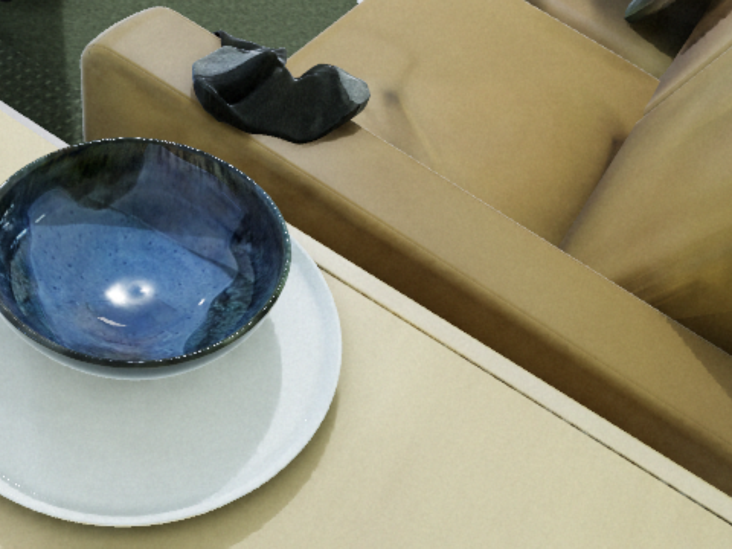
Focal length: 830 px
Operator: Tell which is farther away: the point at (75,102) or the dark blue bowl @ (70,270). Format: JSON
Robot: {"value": "point at (75,102)"}
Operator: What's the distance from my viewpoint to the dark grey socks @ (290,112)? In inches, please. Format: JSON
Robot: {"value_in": 29.7}
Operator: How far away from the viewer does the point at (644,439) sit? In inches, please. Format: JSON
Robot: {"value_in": 27.9}
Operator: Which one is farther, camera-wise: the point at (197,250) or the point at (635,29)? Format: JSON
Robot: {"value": "point at (635,29)"}
